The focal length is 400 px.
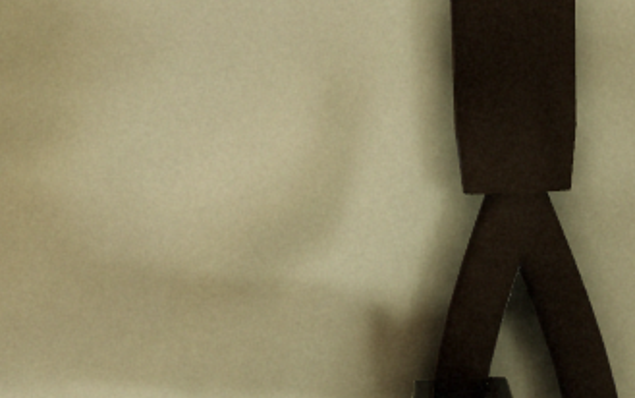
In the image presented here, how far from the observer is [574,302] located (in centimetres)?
10.8

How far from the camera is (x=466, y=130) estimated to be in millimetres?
112

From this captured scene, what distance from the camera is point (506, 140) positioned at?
0.354 feet

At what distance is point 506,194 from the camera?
0.111 meters

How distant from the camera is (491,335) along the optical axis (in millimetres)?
117

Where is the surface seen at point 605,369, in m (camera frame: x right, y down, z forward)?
(0.090, 0.055, 0.108)

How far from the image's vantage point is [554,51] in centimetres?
10.1

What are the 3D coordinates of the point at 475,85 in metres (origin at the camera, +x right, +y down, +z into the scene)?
(0.046, -0.034, 0.109)

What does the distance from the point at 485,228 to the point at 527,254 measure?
0.051 ft

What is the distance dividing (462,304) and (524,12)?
91mm

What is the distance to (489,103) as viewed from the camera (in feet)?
0.356

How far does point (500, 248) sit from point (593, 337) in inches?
1.64

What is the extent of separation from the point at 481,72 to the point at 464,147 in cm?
2.3

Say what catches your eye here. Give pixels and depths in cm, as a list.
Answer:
- dark brown pliers (516, 93): 10.6 cm

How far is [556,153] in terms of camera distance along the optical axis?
4.10 inches
